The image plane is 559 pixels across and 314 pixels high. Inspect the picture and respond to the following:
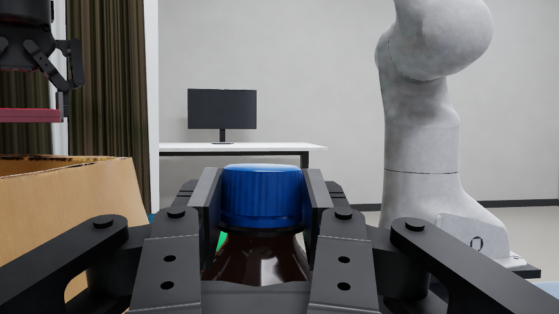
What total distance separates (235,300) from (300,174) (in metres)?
0.069

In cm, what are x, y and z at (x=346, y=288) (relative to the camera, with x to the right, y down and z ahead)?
(1.3, 2.5, 7.8)

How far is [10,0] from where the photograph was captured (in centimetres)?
43.5

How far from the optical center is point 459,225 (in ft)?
1.921

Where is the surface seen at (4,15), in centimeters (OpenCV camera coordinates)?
(-30.0, -15.5, 43.5)

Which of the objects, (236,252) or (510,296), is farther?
(236,252)

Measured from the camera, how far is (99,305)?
0.106 m

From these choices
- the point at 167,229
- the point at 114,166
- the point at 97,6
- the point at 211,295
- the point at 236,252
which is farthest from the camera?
the point at 97,6

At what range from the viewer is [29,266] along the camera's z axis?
89mm

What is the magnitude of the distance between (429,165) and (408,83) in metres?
0.139

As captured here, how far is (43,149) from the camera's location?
136.5 cm

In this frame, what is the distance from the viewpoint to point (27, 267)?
0.088 metres

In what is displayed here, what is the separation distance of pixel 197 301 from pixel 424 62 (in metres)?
0.534

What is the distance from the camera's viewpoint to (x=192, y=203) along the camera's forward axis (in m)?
0.123

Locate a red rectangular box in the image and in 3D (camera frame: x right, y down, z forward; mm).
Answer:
(49,115), at (-256, -47, 446)

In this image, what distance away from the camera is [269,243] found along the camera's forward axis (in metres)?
0.138

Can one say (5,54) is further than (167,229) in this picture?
Yes

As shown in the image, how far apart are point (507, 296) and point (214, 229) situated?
0.085 meters
